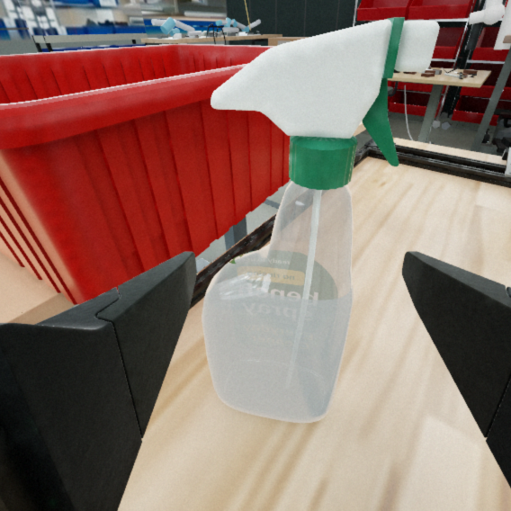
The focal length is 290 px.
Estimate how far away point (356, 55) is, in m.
0.107
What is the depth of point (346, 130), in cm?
12.2
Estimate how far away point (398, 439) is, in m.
0.232
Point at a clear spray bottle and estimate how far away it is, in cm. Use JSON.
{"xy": [295, 298], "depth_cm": 16.3}
